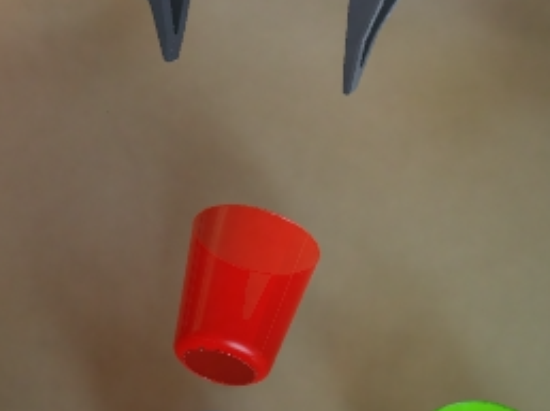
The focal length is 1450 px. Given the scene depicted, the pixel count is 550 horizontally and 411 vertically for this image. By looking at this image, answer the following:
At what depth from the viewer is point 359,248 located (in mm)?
894

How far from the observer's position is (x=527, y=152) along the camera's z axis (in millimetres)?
938

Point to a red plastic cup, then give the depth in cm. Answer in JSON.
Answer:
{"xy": [224, 343], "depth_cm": 78.9}

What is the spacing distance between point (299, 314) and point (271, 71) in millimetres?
200

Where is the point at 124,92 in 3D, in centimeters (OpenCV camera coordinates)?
(-10.1, -7.6, 98.1)

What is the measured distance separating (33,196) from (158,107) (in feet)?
0.350

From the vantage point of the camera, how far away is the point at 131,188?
92.9 centimetres

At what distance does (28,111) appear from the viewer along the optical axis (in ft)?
3.190

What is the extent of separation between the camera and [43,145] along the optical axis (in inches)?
37.53

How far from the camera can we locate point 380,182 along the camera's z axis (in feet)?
3.038

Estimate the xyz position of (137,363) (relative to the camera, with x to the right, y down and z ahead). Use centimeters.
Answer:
(-8.0, 9.2, 84.7)

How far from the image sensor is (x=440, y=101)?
96.7 cm

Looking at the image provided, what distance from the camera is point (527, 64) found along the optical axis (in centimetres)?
98.6

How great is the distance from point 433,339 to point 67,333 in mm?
217
